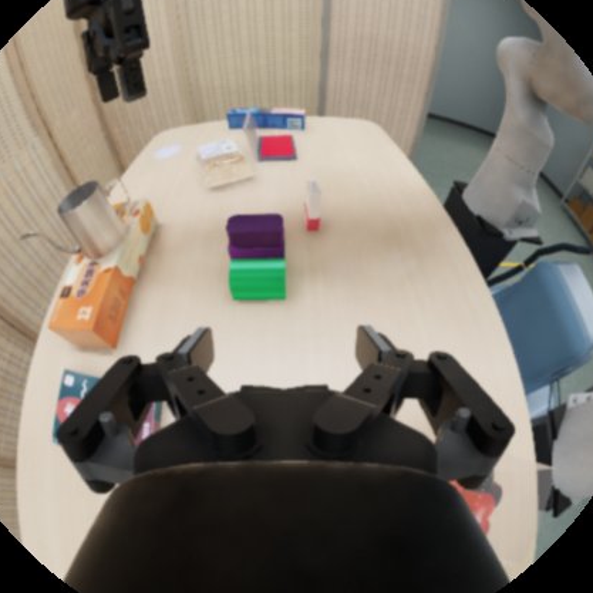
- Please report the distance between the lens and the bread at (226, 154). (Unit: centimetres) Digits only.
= 40.2
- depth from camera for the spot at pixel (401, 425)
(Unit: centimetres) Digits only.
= 6.3
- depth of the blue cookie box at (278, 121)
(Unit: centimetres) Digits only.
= 55.6
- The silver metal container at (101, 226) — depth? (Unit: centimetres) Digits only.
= 23.7
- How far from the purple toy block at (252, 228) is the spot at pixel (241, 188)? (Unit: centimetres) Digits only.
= 21.4
